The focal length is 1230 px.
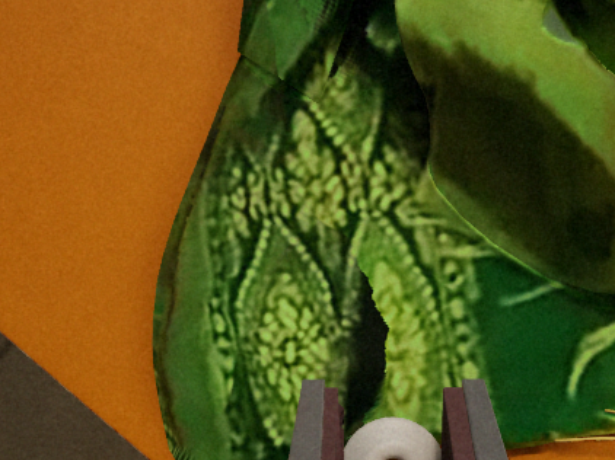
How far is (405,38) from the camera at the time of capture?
9.81 inches

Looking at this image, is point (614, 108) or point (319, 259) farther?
point (319, 259)

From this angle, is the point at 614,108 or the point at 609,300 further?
the point at 609,300

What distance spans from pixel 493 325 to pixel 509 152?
0.126 ft

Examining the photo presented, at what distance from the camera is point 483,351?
26.2 centimetres

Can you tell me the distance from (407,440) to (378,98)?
0.307 ft

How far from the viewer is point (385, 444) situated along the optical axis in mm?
198

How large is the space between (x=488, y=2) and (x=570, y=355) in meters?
0.079

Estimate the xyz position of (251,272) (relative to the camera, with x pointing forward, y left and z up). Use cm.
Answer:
(26.7, 1.2, -0.9)

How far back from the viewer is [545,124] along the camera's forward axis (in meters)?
0.240

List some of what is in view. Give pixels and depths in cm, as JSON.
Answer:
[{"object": "small plug insert", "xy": [423, 451], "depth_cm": 19.9}]

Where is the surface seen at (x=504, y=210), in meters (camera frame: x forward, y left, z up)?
(0.258, -0.042, 0.004)

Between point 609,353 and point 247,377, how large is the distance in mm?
78

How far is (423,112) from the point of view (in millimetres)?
267

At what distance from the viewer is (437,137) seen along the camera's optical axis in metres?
0.261

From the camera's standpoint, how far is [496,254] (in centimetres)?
26.5

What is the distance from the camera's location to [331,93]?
0.887 ft
